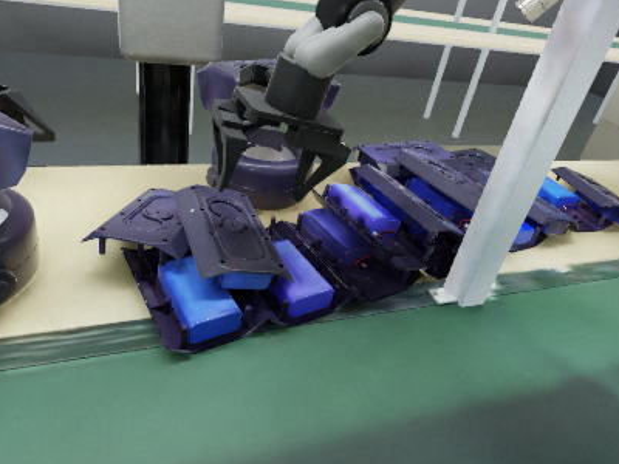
Prompt: Next: the spot at pixel (287, 181) or the dark rectangular casing near (152, 229), which is closer to the camera?
Response: the dark rectangular casing near (152, 229)

Prompt: Next: the dark rectangular cover near (235, 243) or the spot at pixel (189, 56), which is closer to the camera?
Response: the dark rectangular cover near (235, 243)

Prompt: Next: the spot at pixel (169, 385) or the spot at pixel (534, 187), which is closer to the camera?
Response: the spot at pixel (169, 385)

Prompt: Estimate the distance between the camera and the spot at pixel (149, 279). No need to be exact. Say it as you would aloud.
Response: fifty centimetres

Prompt: Depth reading at the spot at pixel (308, 362)? No need to be exact. Say it as you would aloud.
Response: forty-six centimetres

Prompt: Checking: how far is the spot at pixel (129, 235) from my camera right now? No need to be exact. Say it as you would aloud.
Response: forty-seven centimetres

Prompt: Could you tell me how far apart the dark rectangular casing near (152, 229) and the dark rectangular cover near (235, 243) really are? No need to be exact. Say it as you would aloud.
Response: nine centimetres

